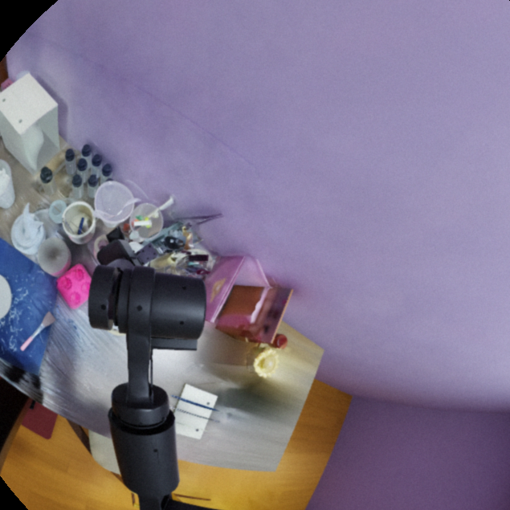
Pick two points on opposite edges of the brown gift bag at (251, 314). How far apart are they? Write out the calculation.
True size ≈ 16.8 cm
Edge pixels: (241, 341), (263, 286)
Size in the image = sqrt((263 - 241)^2 + (341 - 286)^2) = 59 px
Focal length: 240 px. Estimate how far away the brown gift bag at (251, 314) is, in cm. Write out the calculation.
Distance from the camera = focal length * true size / size in the image = 240 * 16.8 / 59 = 68.3 cm
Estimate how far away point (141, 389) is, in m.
0.172
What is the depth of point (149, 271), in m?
0.184
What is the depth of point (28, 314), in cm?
31.3
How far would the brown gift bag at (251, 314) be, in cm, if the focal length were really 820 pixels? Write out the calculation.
Distance from the camera = focal length * true size / size in the image = 820 * 16.8 / 59 = 233.5 cm
